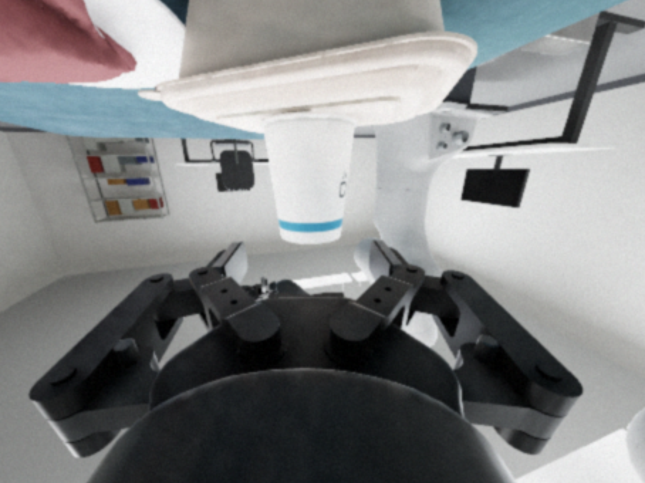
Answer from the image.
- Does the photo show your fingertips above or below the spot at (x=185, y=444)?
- The fingertips appear above the spot at (x=185, y=444) in the photo.
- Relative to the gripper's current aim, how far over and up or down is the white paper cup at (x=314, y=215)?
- About 0.2 inches right and 0.9 inches up.
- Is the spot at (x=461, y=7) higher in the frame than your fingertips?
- Yep.
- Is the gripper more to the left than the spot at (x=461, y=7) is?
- yep
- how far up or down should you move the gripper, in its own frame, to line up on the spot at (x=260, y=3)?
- Jog 5.3 inches up.
